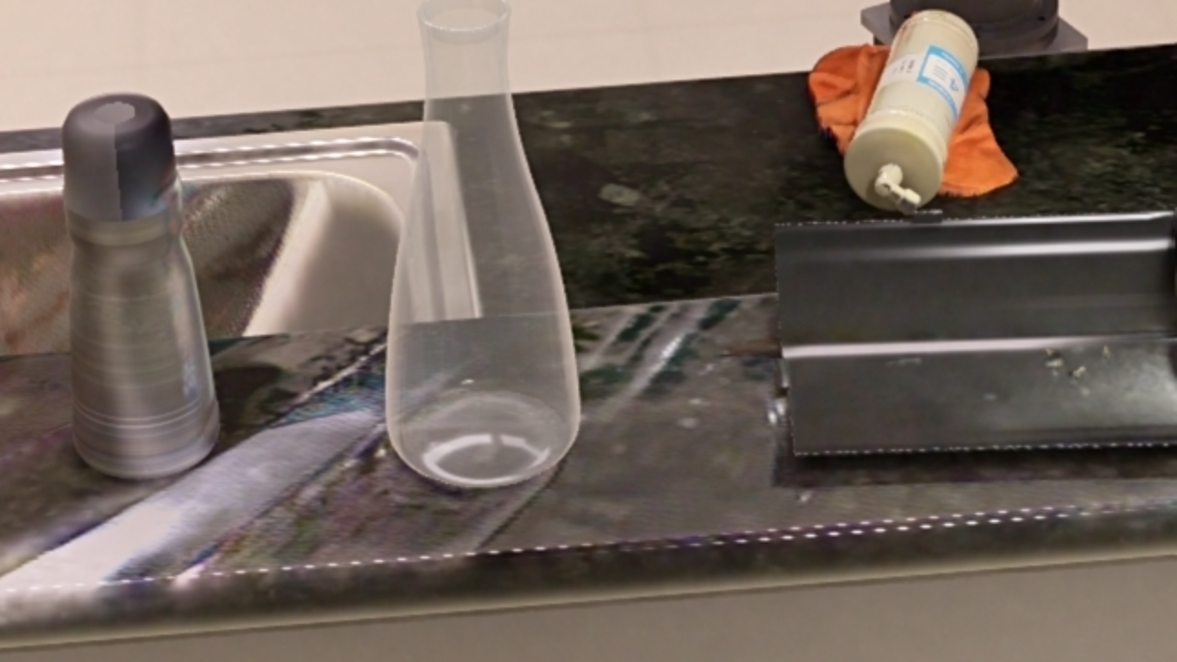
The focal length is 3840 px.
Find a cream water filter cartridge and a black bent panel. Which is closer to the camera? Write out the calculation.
Cream water filter cartridge: pixel (921, 99), depth ≈ 249.5 cm
Black bent panel: pixel (965, 319), depth ≈ 201.8 cm
Compare the depths: 201.8 < 249.5
Closer: black bent panel
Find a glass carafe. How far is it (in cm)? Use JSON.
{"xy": [486, 262], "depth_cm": 186.0}
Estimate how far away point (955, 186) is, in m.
2.501
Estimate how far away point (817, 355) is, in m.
2.002
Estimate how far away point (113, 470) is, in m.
1.931
